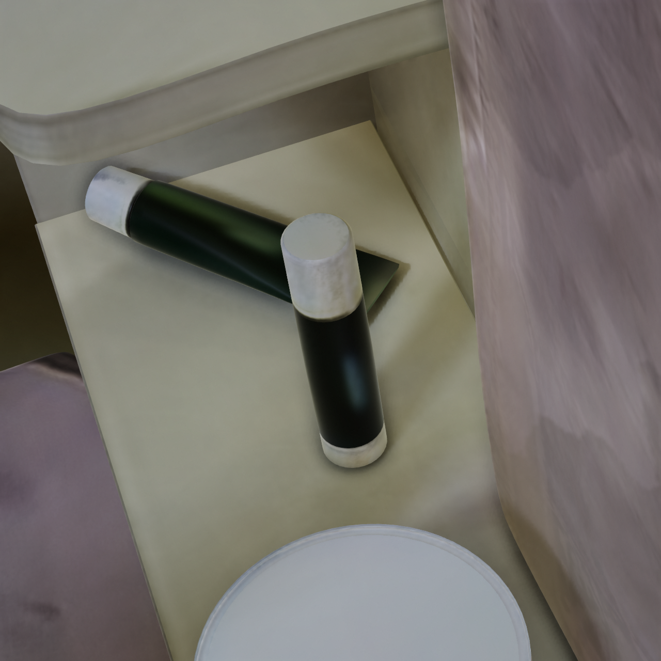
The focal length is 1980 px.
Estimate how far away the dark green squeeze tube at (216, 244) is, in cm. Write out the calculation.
Real span ≈ 1.9 cm
Opposite edges: (206, 270), (232, 205)
Span in pixels = √((232 - 206)² + (270 - 205)²) = 70 px
Depth = focal length · real span / span in pixels = 1980 · 1.9 / 70 = 53.7 cm
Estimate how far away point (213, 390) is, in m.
0.486
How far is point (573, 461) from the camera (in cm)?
34.9
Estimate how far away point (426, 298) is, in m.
0.498
